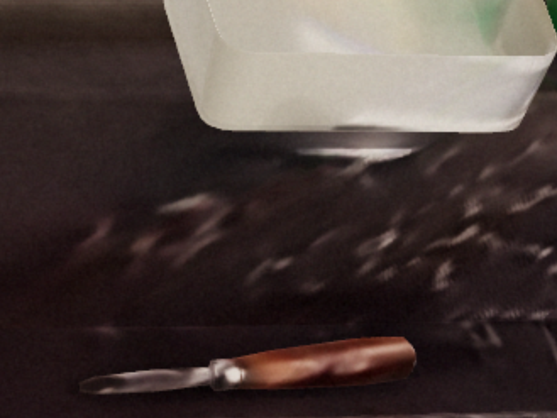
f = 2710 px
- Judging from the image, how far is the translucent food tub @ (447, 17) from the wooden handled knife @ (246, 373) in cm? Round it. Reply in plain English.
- Around 19 cm, point to point.
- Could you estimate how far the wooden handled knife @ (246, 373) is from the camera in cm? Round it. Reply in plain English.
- The wooden handled knife @ (246, 373) sits about 123 cm away.
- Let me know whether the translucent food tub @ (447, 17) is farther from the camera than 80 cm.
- Yes
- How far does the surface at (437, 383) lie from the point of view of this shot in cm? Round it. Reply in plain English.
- Maybe 128 cm.
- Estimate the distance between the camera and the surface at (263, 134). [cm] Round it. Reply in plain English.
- Close to 119 cm.
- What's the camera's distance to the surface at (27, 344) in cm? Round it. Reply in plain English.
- I'd say 124 cm.
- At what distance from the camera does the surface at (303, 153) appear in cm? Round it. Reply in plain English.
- Its depth is about 120 cm.
